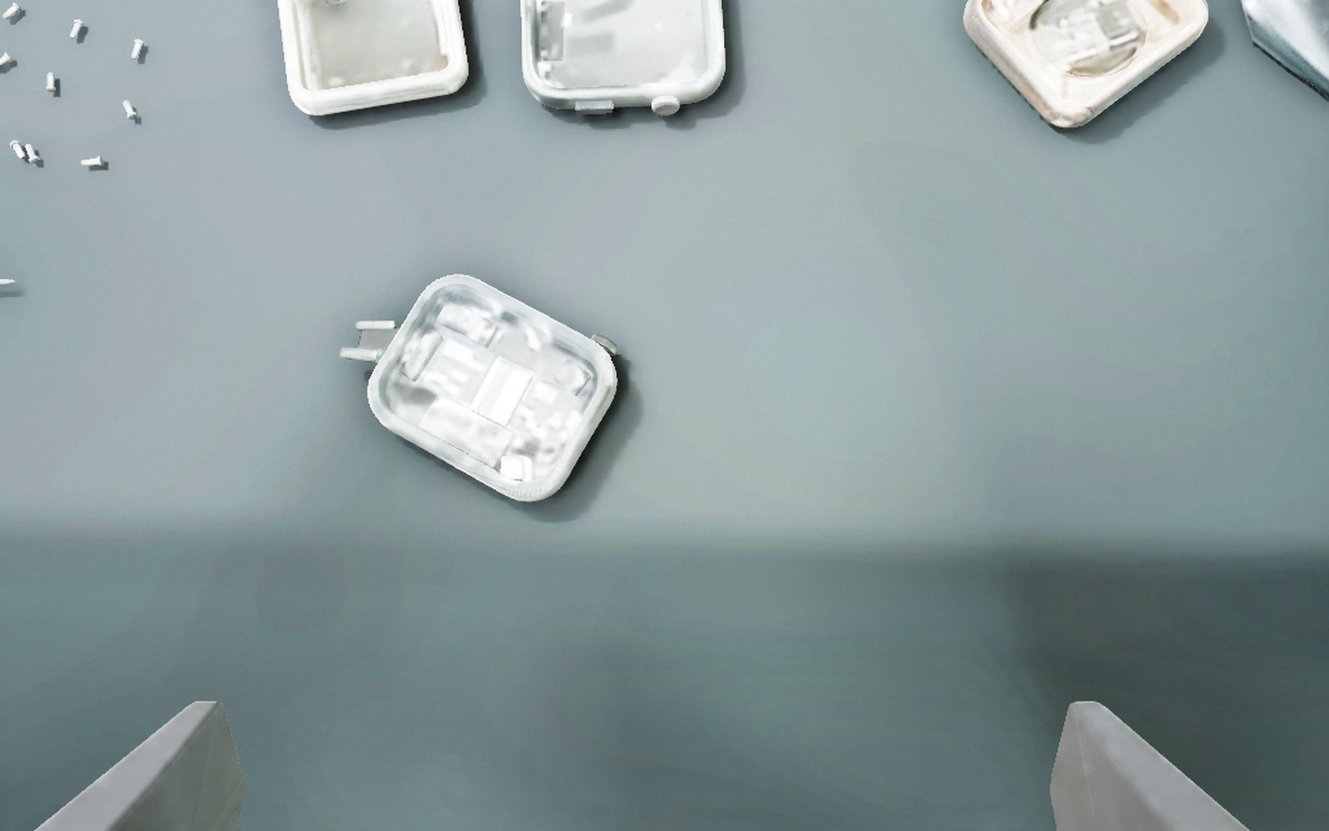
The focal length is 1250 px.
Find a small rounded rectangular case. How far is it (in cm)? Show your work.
Pixel: (545, 397)
Edges: (386, 320), (591, 436)
Size in the image = √((591 − 386)² + (436 − 320)²) = 236 px
Physical size ≈ 4.9 cm
Depth = focal length × physical size ÷ size in the image = 1250 × 4.9 ÷ 236 = 26.0 cm
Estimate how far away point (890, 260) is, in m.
0.268
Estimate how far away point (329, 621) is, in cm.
25.9
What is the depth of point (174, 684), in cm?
26.2
